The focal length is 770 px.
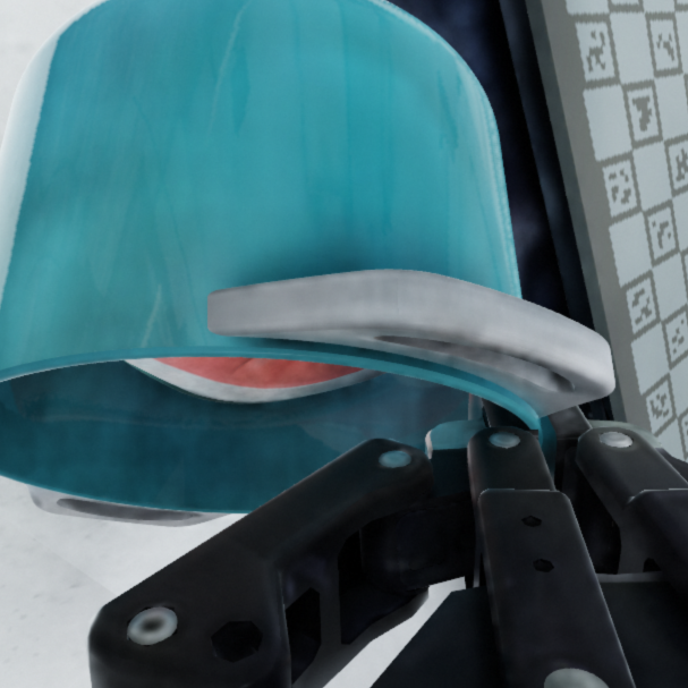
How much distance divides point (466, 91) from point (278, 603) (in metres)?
0.10

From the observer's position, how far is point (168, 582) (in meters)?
0.09

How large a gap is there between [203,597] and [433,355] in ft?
0.14

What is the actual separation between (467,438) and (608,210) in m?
0.20

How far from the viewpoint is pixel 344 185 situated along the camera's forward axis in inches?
4.60

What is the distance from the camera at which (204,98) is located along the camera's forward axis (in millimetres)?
120

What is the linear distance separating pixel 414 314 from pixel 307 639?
5.1cm

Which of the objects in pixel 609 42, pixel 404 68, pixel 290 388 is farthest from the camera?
pixel 609 42

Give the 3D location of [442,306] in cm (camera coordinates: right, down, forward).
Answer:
(1.2, -0.4, 9.2)

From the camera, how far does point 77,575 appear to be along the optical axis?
0.958 ft

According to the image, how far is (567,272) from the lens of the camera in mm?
320

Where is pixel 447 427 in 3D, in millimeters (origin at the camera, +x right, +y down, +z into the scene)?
(19, 15, 142)

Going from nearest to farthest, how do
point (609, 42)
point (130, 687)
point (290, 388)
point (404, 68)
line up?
point (130, 687) < point (404, 68) < point (290, 388) < point (609, 42)

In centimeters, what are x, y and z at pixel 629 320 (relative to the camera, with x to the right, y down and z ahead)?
(12.0, -1.0, 32.5)

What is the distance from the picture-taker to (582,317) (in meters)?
0.33

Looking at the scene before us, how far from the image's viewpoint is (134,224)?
0.11 metres

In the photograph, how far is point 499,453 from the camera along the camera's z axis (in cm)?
12.2

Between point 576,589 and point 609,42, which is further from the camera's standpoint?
point 609,42

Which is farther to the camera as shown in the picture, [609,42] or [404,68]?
[609,42]

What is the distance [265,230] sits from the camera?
0.11 m

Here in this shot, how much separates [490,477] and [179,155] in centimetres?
6.6

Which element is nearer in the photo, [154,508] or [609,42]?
[154,508]

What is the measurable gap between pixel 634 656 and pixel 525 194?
0.838 ft
